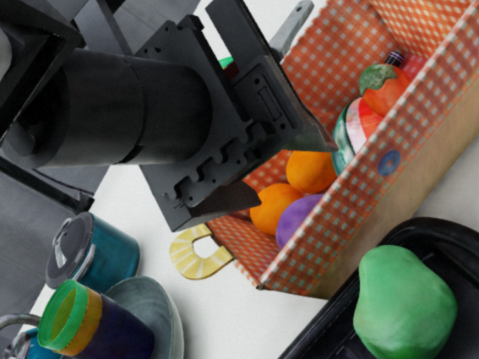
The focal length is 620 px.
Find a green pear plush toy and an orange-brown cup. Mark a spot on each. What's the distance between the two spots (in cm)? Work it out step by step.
Green pear plush toy: pixel (422, 323), depth ≈ 39.9 cm
Orange-brown cup: pixel (96, 309), depth ≈ 65.9 cm
Offset across the image ≈ 25.2 cm
Depth offset = 65.9 − 39.9 = 26.0 cm
Straight-line distance = √(offset across the image² + depth offset²) = √(25.2² + 26.0²) = 36.2 cm
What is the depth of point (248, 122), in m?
0.332
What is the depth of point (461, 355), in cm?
42.2
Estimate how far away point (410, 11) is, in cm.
52.6
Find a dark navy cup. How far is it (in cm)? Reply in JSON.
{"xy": [121, 330], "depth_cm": 67.2}
